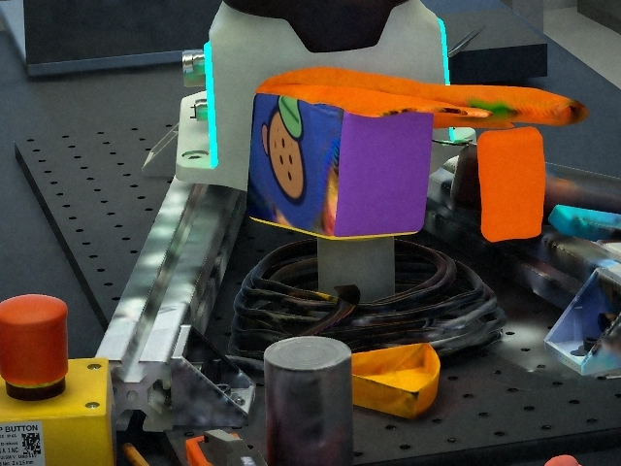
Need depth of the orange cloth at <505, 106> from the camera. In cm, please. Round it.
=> 136
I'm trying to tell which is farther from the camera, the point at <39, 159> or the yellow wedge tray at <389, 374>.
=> point at <39, 159>
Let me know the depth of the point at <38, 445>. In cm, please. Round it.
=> 118
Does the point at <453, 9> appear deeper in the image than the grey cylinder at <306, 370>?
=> Yes.
